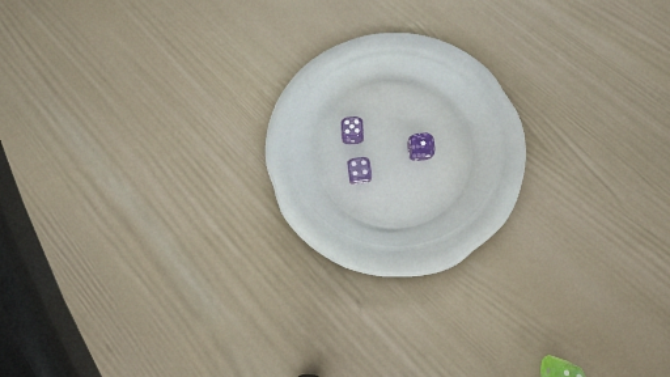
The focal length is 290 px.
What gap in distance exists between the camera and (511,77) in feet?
0.640

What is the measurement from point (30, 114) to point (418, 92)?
28.5 cm

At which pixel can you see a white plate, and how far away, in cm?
(305, 179), 18.2 cm

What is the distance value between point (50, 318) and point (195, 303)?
0.187 m

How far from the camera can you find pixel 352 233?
0.561ft

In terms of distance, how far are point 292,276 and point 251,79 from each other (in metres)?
0.141

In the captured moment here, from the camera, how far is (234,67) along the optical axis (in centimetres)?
21.2

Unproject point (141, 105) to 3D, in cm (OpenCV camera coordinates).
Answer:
(-14.1, -6.1, 21.1)

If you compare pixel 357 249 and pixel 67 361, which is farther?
pixel 357 249

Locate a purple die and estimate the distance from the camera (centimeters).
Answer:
(355, 130), 17.8 centimeters

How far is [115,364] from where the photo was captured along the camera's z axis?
17.4cm

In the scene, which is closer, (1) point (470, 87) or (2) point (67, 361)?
(2) point (67, 361)

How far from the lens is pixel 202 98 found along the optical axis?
0.208 metres

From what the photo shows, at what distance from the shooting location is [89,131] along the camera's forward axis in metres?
0.209

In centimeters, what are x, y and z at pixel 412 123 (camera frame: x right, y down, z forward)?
(5.2, -4.3, 19.1)

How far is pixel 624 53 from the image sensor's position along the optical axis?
0.633ft

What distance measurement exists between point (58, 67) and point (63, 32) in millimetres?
32

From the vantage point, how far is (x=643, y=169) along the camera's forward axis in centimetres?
17.6

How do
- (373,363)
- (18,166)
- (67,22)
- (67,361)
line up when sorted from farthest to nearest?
(67,22)
(18,166)
(373,363)
(67,361)
